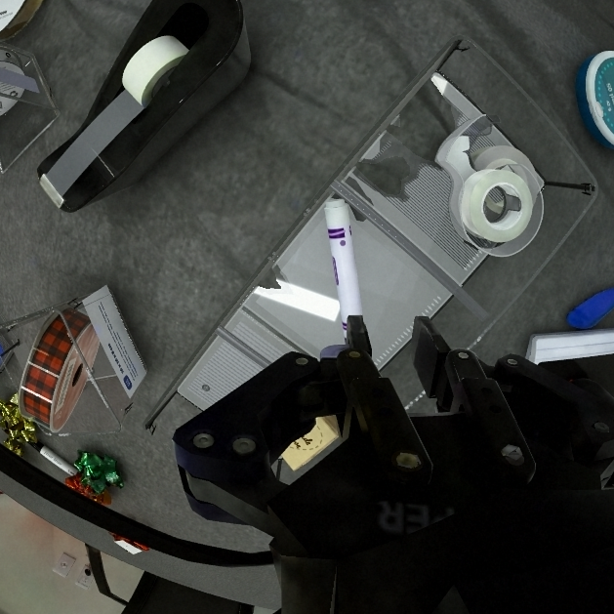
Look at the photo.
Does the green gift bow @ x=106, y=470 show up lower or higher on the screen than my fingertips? Lower
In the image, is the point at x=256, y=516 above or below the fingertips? Below
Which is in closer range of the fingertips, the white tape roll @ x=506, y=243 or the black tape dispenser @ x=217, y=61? The white tape roll
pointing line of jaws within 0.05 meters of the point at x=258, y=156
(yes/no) No
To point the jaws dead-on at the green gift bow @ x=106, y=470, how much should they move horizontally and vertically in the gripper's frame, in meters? Left: 0.259 meters, down: 0.212 meters
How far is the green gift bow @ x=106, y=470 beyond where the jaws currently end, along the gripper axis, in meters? Around 0.074 meters
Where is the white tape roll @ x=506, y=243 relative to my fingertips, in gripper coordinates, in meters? Right: 0.089 meters, up: 0.035 meters, forward: 0.060 meters
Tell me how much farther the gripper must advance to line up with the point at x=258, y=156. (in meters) Around 0.087 meters
